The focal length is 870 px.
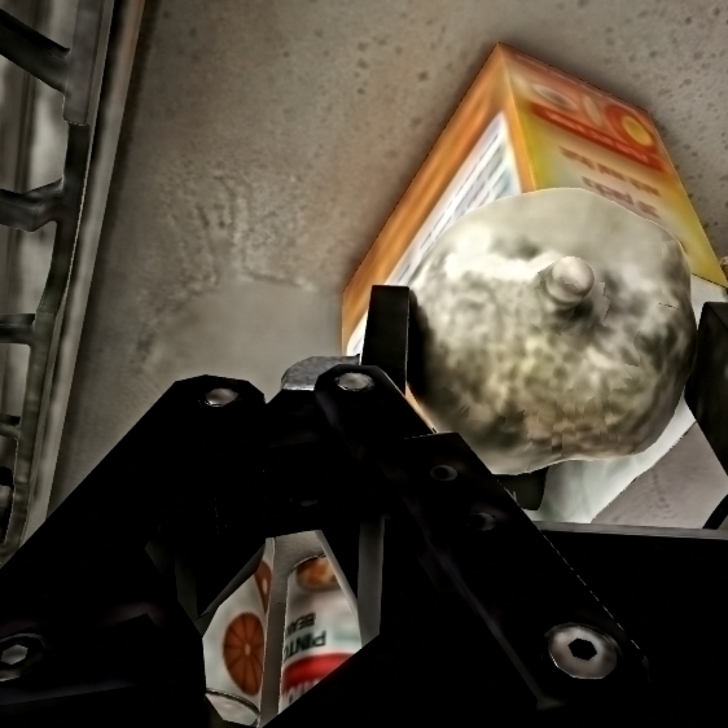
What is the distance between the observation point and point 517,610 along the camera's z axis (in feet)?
0.257

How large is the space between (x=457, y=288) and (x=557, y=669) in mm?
90

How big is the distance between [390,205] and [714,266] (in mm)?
145

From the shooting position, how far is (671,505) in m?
0.533

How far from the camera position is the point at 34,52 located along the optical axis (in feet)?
0.880

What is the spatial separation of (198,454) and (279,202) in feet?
0.889

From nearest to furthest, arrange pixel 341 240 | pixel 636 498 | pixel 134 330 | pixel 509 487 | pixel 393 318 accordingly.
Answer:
pixel 393 318, pixel 509 487, pixel 341 240, pixel 134 330, pixel 636 498

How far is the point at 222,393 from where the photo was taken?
0.118 m

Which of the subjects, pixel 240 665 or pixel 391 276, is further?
pixel 240 665

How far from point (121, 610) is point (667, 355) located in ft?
0.345

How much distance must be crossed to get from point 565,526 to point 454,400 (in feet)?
0.178

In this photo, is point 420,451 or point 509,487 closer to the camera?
point 420,451

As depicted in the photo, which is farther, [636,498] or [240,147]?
[636,498]

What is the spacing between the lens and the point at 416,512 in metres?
0.092

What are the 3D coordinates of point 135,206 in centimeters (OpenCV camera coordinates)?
(-9.7, -6.7, 36.8)

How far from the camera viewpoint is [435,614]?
89 mm

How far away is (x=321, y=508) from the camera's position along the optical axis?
0.409 ft

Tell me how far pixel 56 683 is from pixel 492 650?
0.123 feet

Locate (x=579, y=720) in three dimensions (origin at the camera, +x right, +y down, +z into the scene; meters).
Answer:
(0.017, 0.028, 0.070)

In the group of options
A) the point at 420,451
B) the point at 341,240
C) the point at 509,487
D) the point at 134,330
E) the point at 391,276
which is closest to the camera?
the point at 420,451

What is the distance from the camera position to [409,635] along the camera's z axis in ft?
0.284

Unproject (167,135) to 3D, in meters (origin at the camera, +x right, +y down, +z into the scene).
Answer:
(-0.077, -0.090, 0.341)

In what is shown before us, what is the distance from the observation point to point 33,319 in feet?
1.181
